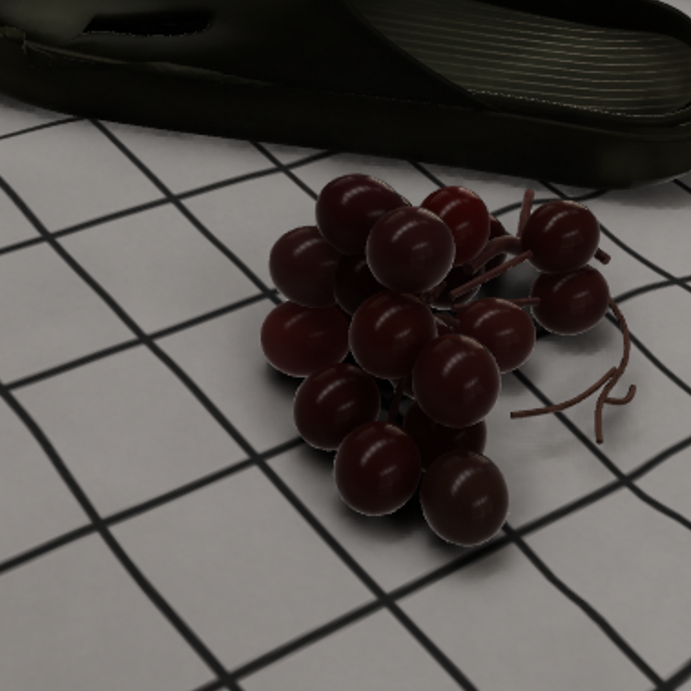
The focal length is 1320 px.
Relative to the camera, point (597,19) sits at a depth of 453 millimetres.
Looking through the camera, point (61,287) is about 343 millimetres away.
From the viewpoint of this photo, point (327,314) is 319 millimetres away.
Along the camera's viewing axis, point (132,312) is 339 millimetres out.
